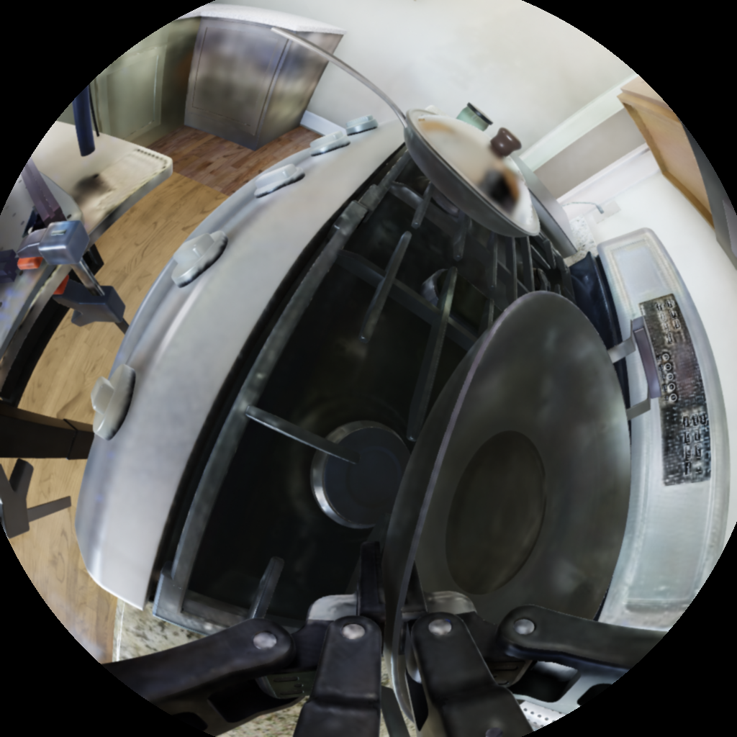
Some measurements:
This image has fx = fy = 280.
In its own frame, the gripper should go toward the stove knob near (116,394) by 15.5 centimeters left and 5.6 centimeters up.
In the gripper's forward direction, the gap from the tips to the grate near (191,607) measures 1.8 centimeters.
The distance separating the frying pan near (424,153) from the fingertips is 36.7 centimeters.
